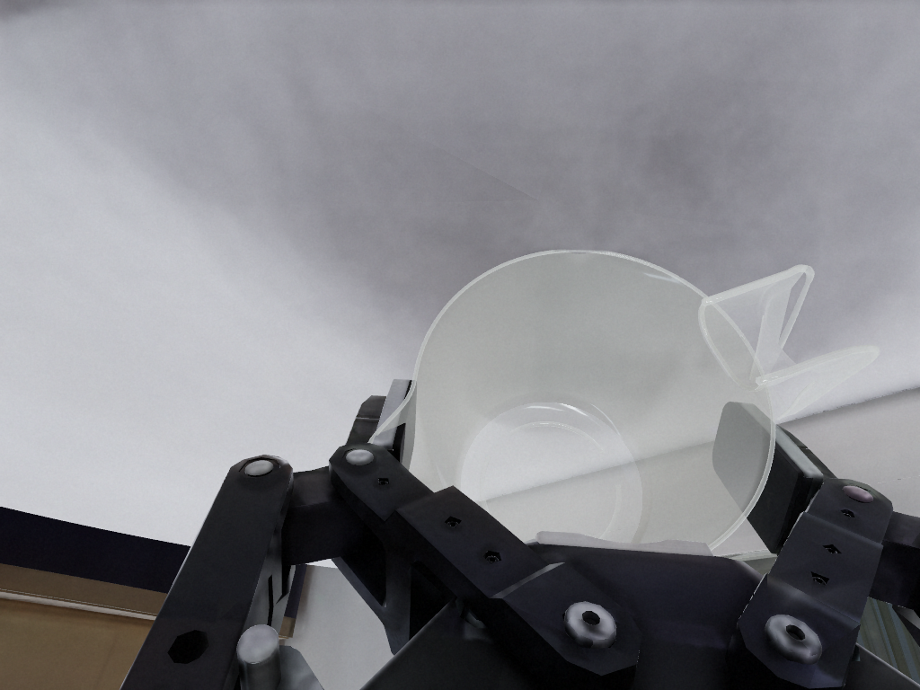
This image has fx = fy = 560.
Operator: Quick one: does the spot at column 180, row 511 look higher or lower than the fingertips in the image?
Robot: Lower.
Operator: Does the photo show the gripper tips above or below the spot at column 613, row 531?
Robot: Above.
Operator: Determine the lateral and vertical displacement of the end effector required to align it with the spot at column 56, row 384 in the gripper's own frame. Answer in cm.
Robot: Left 19.8 centimeters, down 2.1 centimeters.
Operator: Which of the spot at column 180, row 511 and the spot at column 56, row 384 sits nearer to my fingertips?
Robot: The spot at column 56, row 384.
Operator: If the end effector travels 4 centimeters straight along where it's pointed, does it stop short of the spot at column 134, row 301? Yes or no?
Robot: No.
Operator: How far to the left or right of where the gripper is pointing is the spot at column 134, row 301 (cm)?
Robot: Left 13.4 centimeters.
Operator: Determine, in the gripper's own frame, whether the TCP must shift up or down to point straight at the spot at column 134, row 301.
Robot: Up.
